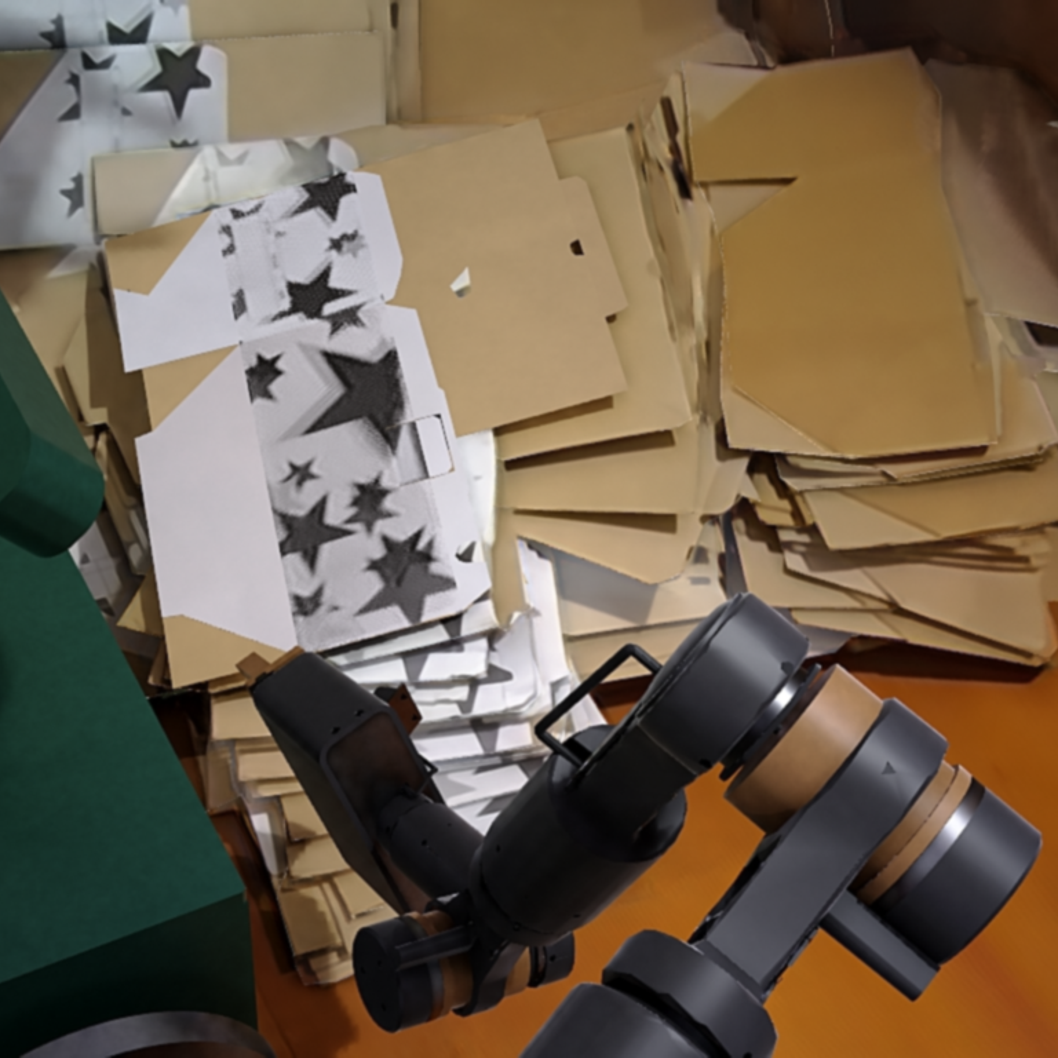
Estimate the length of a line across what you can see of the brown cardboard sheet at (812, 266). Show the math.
Actual size ≈ 17.1 cm
Edge pixels: (724, 283), (958, 240)
Apparent size = sqrt((958 - 724)^2 + (283 - 240)^2) = 238 px
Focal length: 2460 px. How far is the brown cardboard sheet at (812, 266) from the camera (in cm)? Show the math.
Distance from the camera = focal length * actual size / apparent size = 2460 * 17.1 / 238 = 176.7 cm
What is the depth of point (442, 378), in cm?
163.2
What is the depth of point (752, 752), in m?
0.895
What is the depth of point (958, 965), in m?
1.516
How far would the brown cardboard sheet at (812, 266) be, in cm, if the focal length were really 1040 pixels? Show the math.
Distance from the camera = focal length * actual size / apparent size = 1040 * 17.1 / 238 = 74.7 cm
